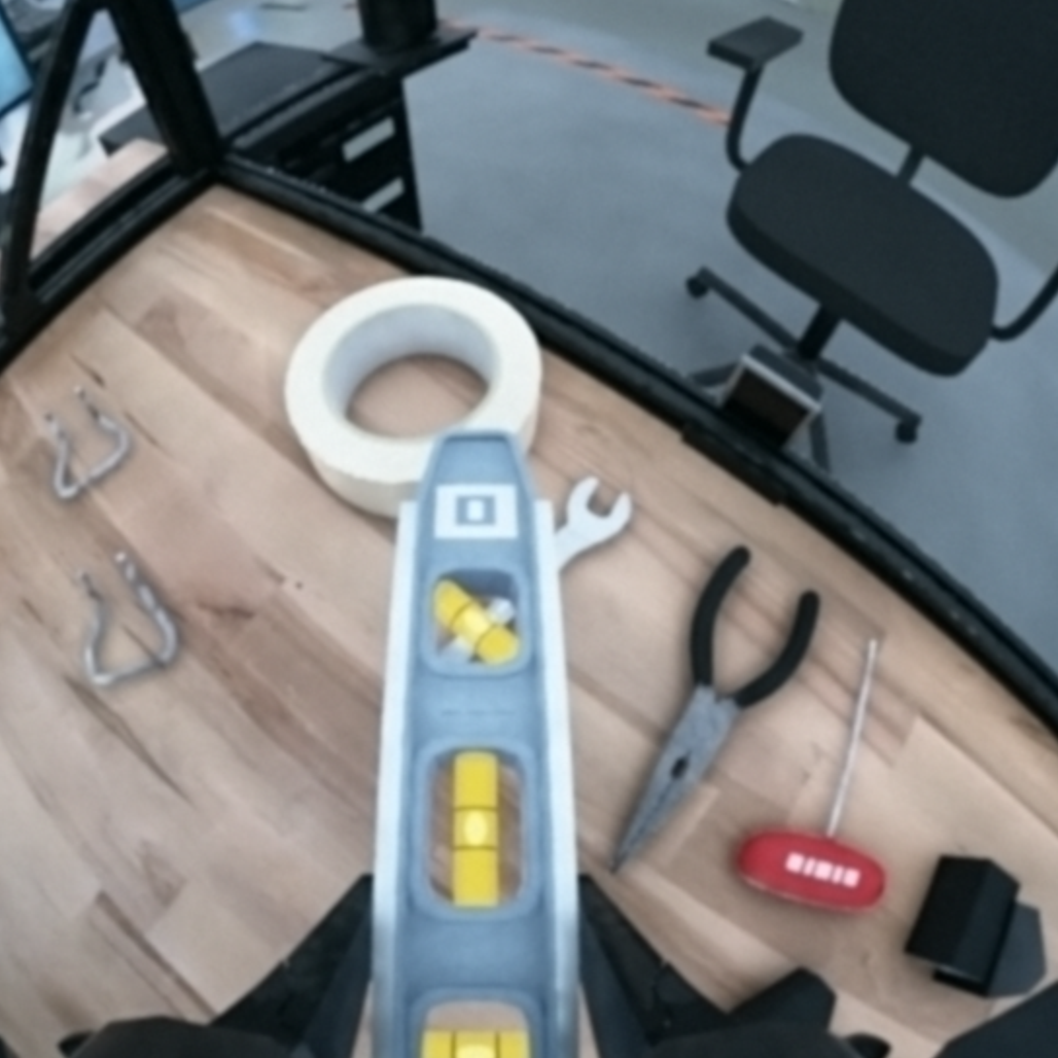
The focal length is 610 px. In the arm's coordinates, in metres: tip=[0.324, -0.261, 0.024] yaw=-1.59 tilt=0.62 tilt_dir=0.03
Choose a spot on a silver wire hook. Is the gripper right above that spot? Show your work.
Silver wire hook: pixel (107, 677)
Going straight down, the gripper lands at: (485, 837)
Gap right in the picture ~ -0.180 m
Gap up in the picture ~ 0.059 m
Picture right, in the arm's axes = (cos(yaw), sin(yaw)) = (cos(-1.59), sin(-1.59)) = (-0.019, -1.000)
Picture up, in the arm's axes = (-sin(yaw), cos(yaw)) = (1.000, -0.019)
Move = gap right * picture right + gap up * picture up = -0.180 * (-0.019, -1.000) + 0.059 * (1.000, -0.019) = (0.062, 0.179) m
New position = tip + move = (0.324, -0.261) + (0.062, 0.179) = (0.386, -0.082) m
Length of the move = sqrt(0.062**2 + 0.179**2) = 0.189 m
Lined up (within 0.02 m)? 0.189 >= 0.02, so no
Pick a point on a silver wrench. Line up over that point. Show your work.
Silver wrench: pixel (566, 541)
Going straight down, the gripper lands at: (485, 837)
Gap right in the picture ~ 0.037 m
Gap up in the picture ~ 0.127 m
Picture right, in the arm's axes = (cos(yaw), sin(yaw)) = (cos(-1.59), sin(-1.59)) = (-0.019, -1.000)
Picture up, in the arm's axes = (-sin(yaw), cos(yaw)) = (1.000, -0.019)
Move = gap right * picture right + gap up * picture up = 0.037 * (-0.019, -1.000) + 0.127 * (1.000, -0.019) = (0.126, -0.039) m
New position = tip + move = (0.324, -0.261) + (0.126, -0.039) = (0.450, -0.300) m
Length of the move = sqrt(0.126**2 + (-0.039)**2) = 0.132 m
Lined up to begin with (within 0.02 m)? 0.132 >= 0.02, so no
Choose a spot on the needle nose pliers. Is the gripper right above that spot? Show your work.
Needle nose pliers: pixel (652, 810)
Going straight down, the gripper lands at: (485, 837)
Gap right in the picture ~ 0.067 m
Gap up in the picture ~ 0.010 m
Picture right, in the arm's axes = (cos(yaw), sin(yaw)) = (cos(-1.59), sin(-1.59)) = (-0.019, -1.000)
Picture up, in the arm's axes = (-sin(yaw), cos(yaw)) = (1.000, -0.019)
Move = gap right * picture right + gap up * picture up = 0.067 * (-0.019, -1.000) + 0.010 * (1.000, -0.019) = (0.009, -0.067) m
New position = tip + move = (0.324, -0.261) + (0.009, -0.067) = (0.333, -0.328) m
Length of the move = sqrt(0.009**2 + (-0.067)**2) = 0.068 m
Lined up (within 0.02 m)? 0.068 >= 0.02, so no
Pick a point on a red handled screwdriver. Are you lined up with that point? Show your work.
Red handled screwdriver: pixel (843, 870)
Going straight down, the gripper lands at: (485, 837)
Gap right in the picture ~ 0.153 m
Gap up in the picture ~ -0.027 m
Picture right, in the arm's axes = (cos(yaw), sin(yaw)) = (cos(-1.59), sin(-1.59)) = (-0.019, -1.000)
Picture up, in the arm's axes = (-sin(yaw), cos(yaw)) = (1.000, -0.019)
Move = gap right * picture right + gap up * picture up = 0.153 * (-0.019, -1.000) + (-0.027) * (1.000, -0.019) = (-0.030, -0.152) m
New position = tip + move = (0.324, -0.261) + (-0.030, -0.152) = (0.294, -0.413) m
Length of the move = sqrt((-0.030)**2 + (-0.152)**2) = 0.155 m
Lined up (within 0.02 m)? 0.155 >= 0.02, so no
